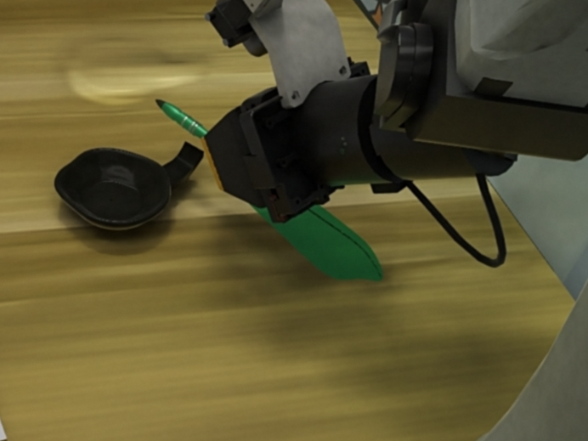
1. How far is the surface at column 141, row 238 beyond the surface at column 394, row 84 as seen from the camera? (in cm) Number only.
20.9
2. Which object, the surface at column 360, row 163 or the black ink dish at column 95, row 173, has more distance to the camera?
black ink dish at column 95, row 173
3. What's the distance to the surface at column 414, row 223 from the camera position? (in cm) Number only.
59.9
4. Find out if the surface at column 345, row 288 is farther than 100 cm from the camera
no
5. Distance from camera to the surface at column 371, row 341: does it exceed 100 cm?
no
